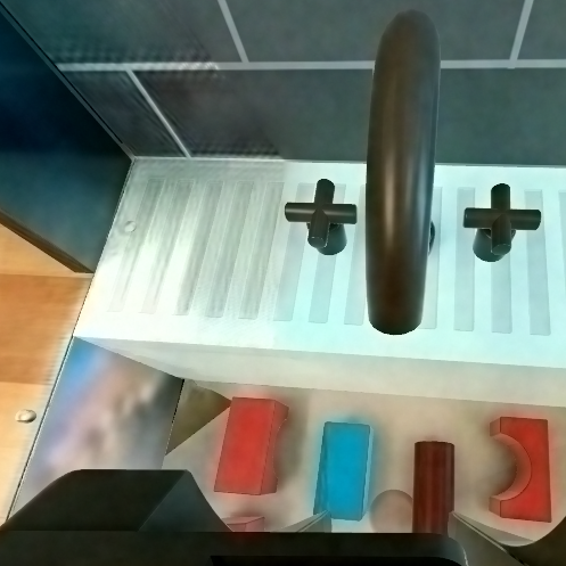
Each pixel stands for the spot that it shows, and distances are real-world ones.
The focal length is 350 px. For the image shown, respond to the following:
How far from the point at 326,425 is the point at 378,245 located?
0.17m

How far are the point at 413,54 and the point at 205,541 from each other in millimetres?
87

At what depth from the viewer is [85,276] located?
0.23m

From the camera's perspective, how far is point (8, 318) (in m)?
0.24

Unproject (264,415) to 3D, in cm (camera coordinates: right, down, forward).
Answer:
(-0.4, 8.9, 22.3)

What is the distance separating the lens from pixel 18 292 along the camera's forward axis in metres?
0.24

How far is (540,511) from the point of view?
0.441ft

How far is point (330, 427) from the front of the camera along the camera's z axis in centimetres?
20.3

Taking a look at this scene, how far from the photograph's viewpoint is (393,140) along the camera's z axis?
0.222 feet

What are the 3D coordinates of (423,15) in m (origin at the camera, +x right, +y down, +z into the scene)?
(0.033, -0.053, 0.080)

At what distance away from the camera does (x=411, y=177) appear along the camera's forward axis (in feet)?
0.22

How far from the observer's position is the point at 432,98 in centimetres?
7.0
